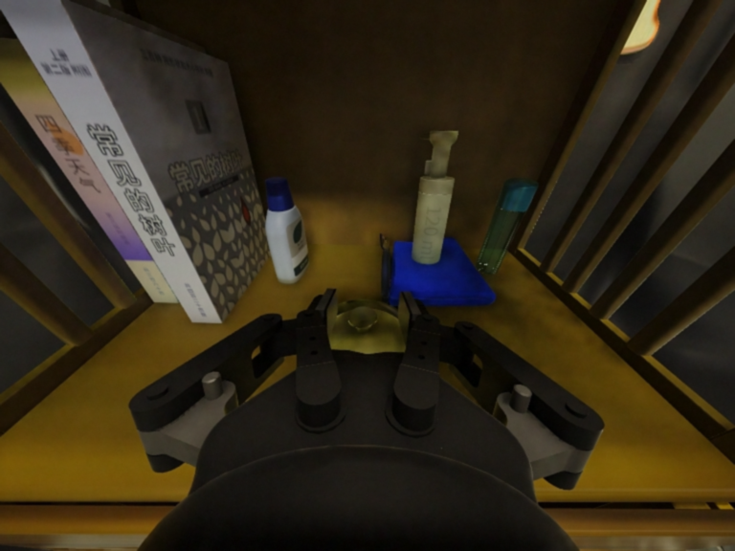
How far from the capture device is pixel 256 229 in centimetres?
33.0

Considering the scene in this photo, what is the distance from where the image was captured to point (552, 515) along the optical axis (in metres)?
0.14

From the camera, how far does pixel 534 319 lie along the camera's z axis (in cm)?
27.9

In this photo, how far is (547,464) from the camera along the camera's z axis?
0.200ft

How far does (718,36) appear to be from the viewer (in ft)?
1.82

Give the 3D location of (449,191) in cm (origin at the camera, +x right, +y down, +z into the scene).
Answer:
(11.0, -11.3, 29.9)

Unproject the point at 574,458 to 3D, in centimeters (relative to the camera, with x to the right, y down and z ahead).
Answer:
(5.9, 5.2, 6.3)

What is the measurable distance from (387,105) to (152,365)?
40.5 cm

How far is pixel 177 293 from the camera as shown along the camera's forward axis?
0.23 metres

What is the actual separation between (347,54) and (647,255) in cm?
39.6

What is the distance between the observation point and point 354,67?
280mm

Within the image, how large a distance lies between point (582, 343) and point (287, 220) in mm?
372

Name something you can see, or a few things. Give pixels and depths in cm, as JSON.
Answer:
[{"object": "blue folded towel", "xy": [466, 282], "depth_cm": 29.6}, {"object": "thick patterned book", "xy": [182, 150], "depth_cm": 19.4}, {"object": "small white bottle", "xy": [293, 259], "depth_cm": 30.0}, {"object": "clear bottle", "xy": [501, 222], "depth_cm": 30.7}, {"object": "pump bottle", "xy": [423, 238], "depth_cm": 33.3}]

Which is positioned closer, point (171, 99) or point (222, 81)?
point (171, 99)

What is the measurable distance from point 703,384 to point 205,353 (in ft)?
4.06

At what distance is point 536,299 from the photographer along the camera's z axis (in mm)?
309

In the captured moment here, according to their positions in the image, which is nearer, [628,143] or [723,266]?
[723,266]

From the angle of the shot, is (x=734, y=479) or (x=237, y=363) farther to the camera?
(x=734, y=479)
